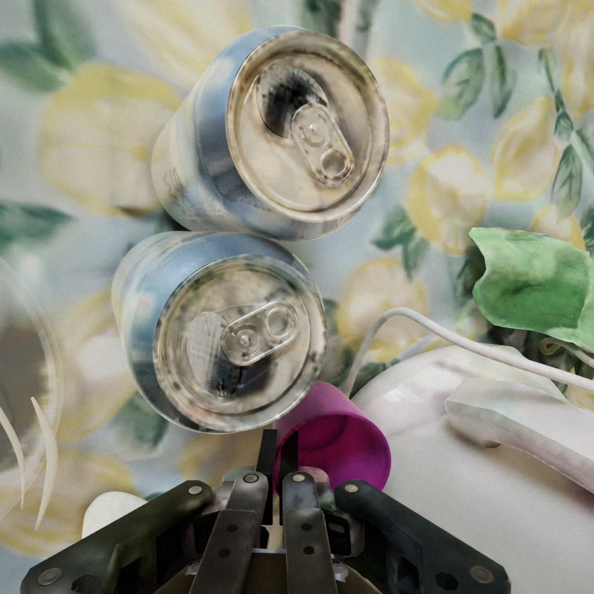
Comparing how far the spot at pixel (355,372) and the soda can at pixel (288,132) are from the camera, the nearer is the soda can at pixel (288,132).
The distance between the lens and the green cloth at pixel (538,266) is 0.321m.
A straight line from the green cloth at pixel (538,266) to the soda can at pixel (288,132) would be 0.266m long.
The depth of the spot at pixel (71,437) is 0.225m.
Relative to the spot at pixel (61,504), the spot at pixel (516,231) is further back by 0.101m.
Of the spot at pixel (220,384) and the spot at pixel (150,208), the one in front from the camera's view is the spot at pixel (220,384).
